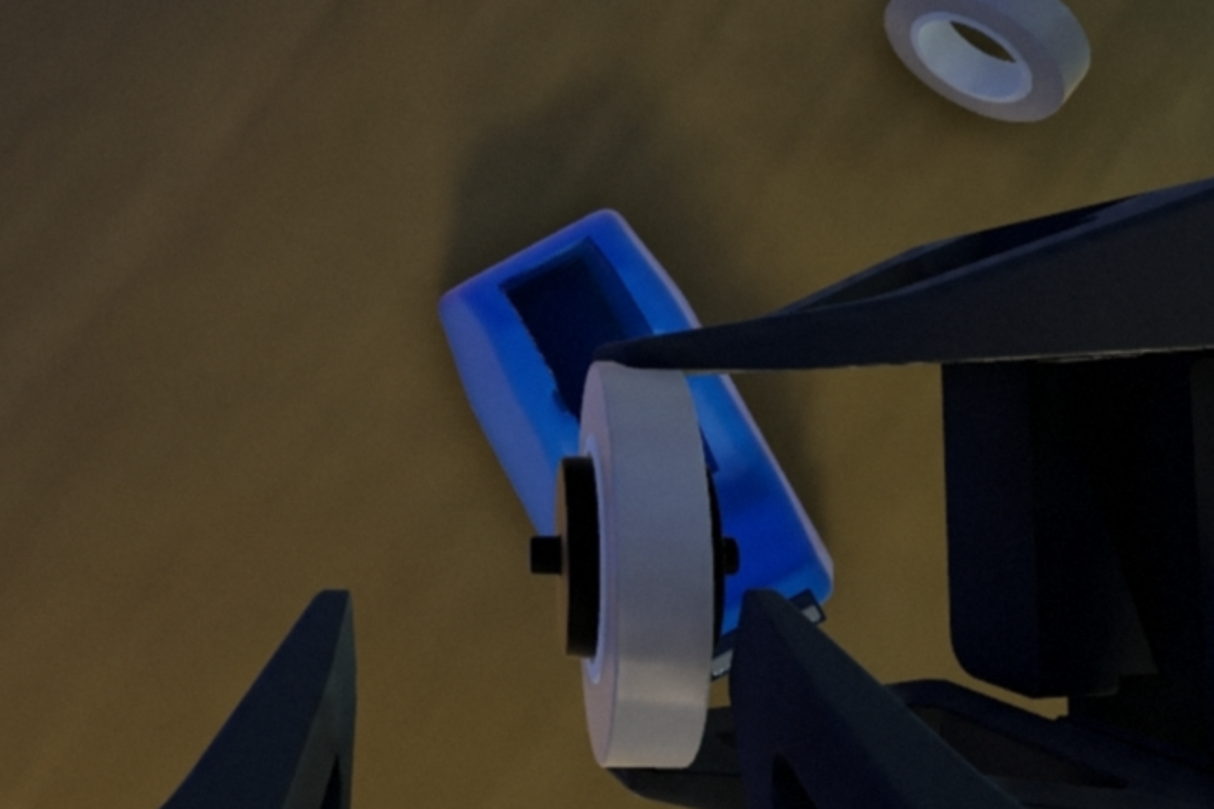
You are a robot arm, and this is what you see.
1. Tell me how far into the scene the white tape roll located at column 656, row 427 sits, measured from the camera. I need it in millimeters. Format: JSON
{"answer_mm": 116}
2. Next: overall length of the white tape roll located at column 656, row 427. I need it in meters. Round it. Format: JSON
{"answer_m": 0.04}
